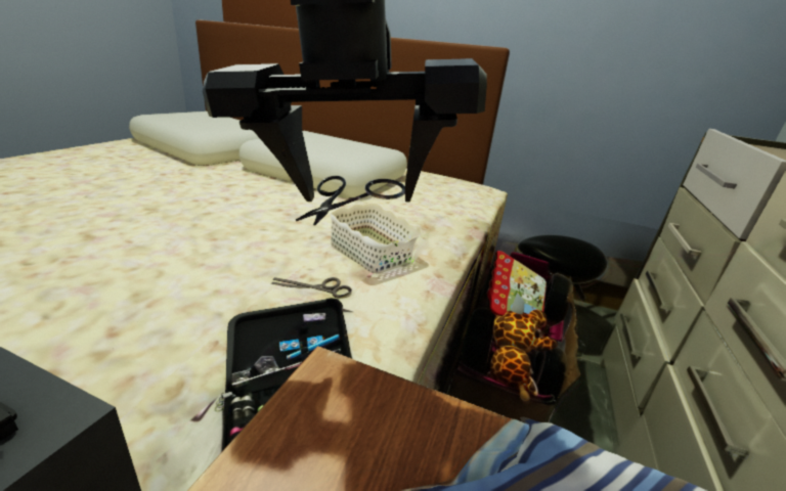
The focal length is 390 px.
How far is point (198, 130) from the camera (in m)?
1.429
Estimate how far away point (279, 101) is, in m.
0.276
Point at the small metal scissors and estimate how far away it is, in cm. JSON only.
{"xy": [325, 207], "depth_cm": 29.5}
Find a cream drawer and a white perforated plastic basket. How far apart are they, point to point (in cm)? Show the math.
Cream drawer: at (662, 280), depth: about 121.5 cm
White perforated plastic basket: at (368, 228), depth: about 97.8 cm
Difference in the image plane: about 90.8 cm
Depth difference = 121.5 - 97.8 = 23.7 cm
Straight-line distance = sqrt(difference in the image plane^2 + depth difference^2) = sqrt(90.8^2 + 23.7^2) = 93.8 cm
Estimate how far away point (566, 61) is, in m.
1.650
